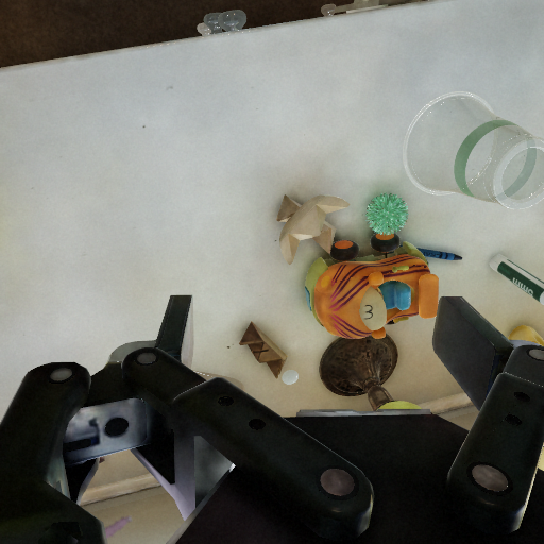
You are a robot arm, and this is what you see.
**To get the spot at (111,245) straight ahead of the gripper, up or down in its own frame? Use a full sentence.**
In the gripper's frame, pointing straight at the spot at (111,245) requires the gripper to move down.

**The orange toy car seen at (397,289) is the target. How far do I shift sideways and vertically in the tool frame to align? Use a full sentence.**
Aligning the claw with the orange toy car seen at (397,289) in the gripper's frame takes 122 mm right and 106 mm down.

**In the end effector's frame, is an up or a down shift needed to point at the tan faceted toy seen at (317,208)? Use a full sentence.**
In the gripper's frame, the vertical direction toward the tan faceted toy seen at (317,208) is down.

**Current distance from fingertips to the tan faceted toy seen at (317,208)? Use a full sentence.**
Distance from the claw tips to the tan faceted toy seen at (317,208) is estimated at 234 mm.

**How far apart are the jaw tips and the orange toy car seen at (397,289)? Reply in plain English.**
Straight-line range from the fingertips to the orange toy car seen at (397,289): 286 mm.

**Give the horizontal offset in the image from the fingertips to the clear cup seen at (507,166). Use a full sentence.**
The TCP must translate sideways to align with the clear cup seen at (507,166), by 171 mm right.

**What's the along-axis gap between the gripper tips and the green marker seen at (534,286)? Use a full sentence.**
The along-axis distance from the fingertips to the green marker seen at (534,286) works out to 234 mm.

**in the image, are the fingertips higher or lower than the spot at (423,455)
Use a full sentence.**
In the image, the fingertips appear higher than the spot at (423,455).

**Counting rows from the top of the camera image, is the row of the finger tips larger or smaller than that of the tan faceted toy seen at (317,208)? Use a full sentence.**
The row number is larger for the finger tips.

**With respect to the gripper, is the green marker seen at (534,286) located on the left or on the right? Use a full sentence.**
Aligning the TCP with the green marker seen at (534,286) requires a shift to the right.

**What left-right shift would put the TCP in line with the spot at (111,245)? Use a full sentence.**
The sideways correction needed to align the end effector with the spot at (111,245) is 142 mm left.

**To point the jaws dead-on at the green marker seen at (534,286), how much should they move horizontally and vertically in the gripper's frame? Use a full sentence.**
To center the green marker seen at (534,286) on the tool axis, the gripper moves 255 mm right and 106 mm down.

